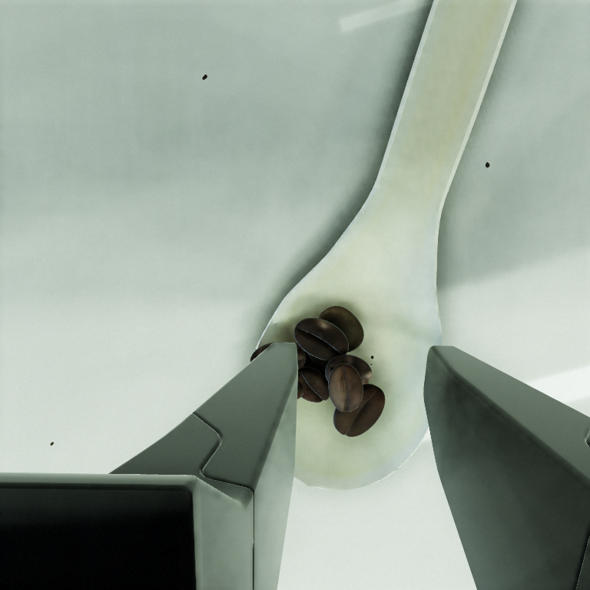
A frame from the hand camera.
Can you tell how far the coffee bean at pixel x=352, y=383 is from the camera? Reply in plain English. I'd estimate 11.8 cm.
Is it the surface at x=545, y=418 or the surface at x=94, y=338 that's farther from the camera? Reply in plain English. The surface at x=94, y=338, by depth.
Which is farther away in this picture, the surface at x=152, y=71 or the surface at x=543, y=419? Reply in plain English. That's the surface at x=152, y=71.
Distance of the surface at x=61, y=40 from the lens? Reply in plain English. Roughly 11.5 cm.
